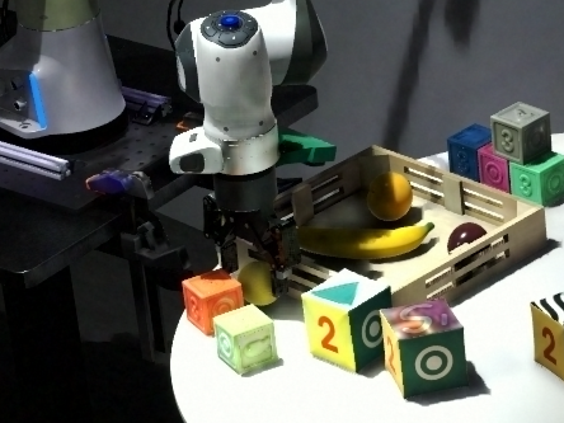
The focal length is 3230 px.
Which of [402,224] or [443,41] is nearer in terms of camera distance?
[402,224]

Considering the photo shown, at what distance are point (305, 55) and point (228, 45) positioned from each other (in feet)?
0.451

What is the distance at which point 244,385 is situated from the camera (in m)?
3.735

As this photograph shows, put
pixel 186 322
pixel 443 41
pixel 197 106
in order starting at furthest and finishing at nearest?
pixel 443 41 → pixel 197 106 → pixel 186 322

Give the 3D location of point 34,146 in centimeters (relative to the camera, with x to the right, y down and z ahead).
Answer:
(-32.7, -8.6, 427.0)

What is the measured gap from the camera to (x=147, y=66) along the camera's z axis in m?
4.502

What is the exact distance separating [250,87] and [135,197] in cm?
42.4

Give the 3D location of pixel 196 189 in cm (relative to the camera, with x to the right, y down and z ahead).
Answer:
(-15.0, -3.8, 566.1)

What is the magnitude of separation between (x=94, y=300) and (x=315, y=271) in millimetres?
1693

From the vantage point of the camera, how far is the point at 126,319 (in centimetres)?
543.6

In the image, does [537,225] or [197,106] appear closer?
[537,225]

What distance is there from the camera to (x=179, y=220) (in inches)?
225.83

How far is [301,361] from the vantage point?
3.771 metres

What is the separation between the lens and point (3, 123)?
4.262m

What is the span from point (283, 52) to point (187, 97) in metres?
0.592

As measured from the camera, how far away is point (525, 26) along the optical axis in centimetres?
484.0

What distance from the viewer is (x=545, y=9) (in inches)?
188.64
